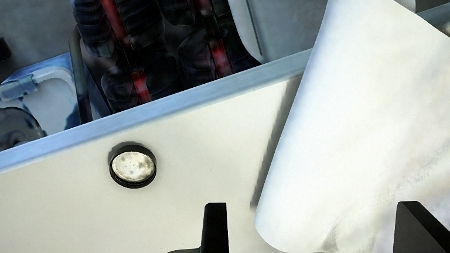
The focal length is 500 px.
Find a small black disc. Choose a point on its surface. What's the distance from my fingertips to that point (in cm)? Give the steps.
Where the fingertips would meet: at (308, 223), depth: about 16.8 cm
Small black disc: at (129, 171), depth: about 54.3 cm
Ahead = object depth - fingertip depth = 54.3 - 16.8 = 37.5 cm
Right of the fingertips: about -13.3 cm
Down from the fingertips: about 1.6 cm
Total distance = sqrt(ahead^2 + right^2 + down^2) = sqrt(37.5^2 + (-13.3)^2 + 1.6^2) = 39.8 cm
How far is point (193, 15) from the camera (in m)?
1.116
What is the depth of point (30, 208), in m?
0.566
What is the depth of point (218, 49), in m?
1.207
